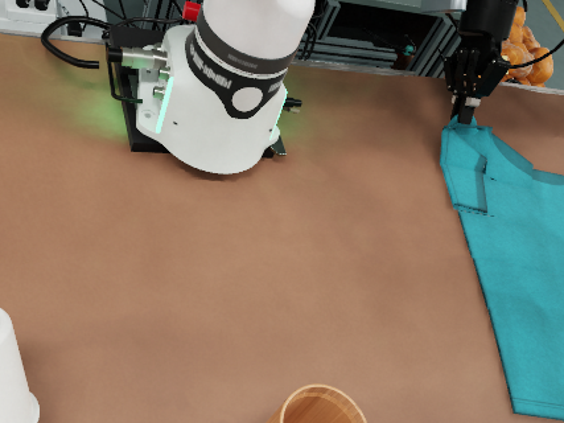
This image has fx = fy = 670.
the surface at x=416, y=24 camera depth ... 189 centimetres.
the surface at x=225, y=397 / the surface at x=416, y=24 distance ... 148 centimetres.
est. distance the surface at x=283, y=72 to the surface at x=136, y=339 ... 33 centimetres.
